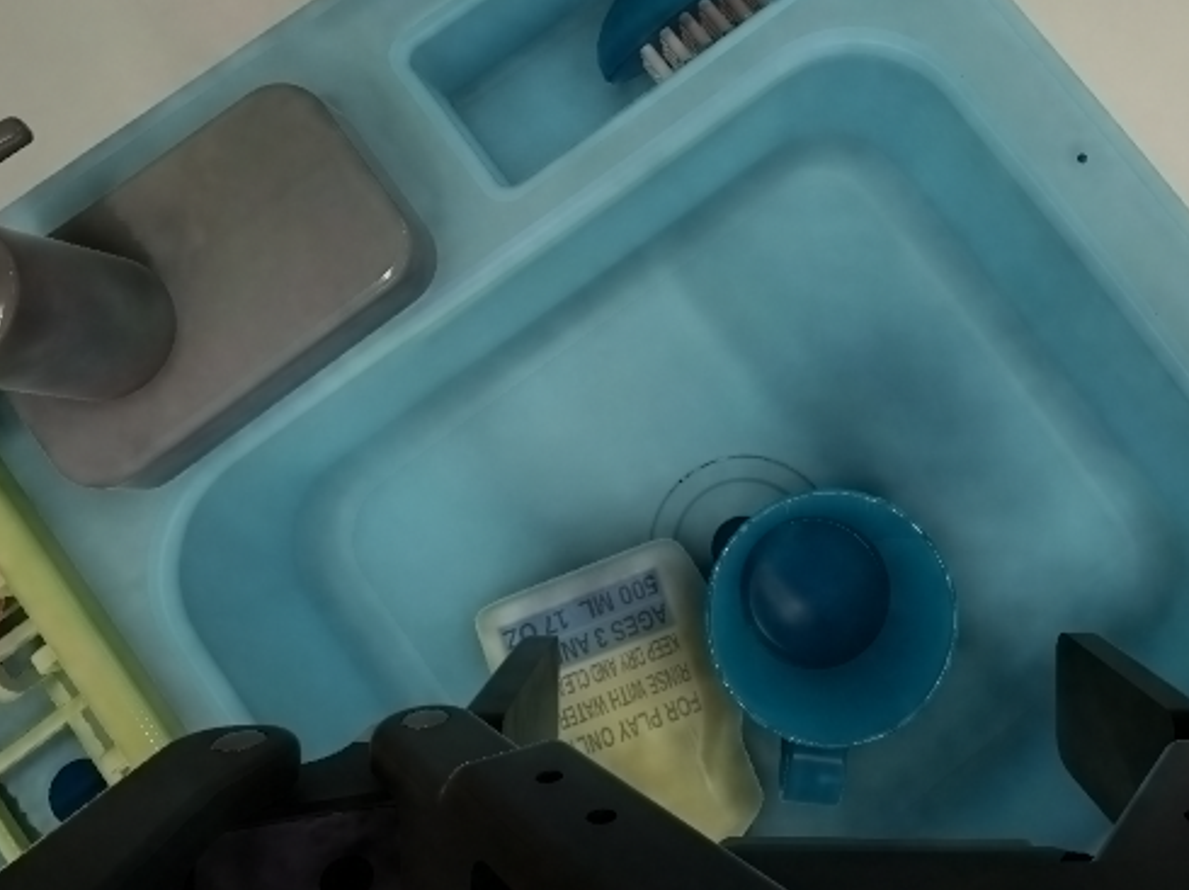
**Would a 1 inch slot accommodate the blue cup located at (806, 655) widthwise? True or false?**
False.

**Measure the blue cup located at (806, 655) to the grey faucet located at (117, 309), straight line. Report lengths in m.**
0.18 metres.

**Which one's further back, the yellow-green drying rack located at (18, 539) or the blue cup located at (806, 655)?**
The blue cup.

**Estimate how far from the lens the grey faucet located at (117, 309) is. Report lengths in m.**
0.16 metres.

